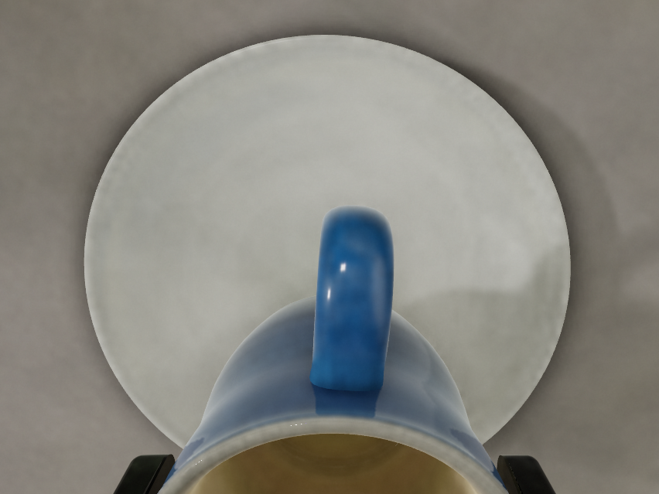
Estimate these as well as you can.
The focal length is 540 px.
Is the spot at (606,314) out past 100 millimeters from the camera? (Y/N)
Y
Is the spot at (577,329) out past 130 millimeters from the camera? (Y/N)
Y
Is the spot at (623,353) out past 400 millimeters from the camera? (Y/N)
N
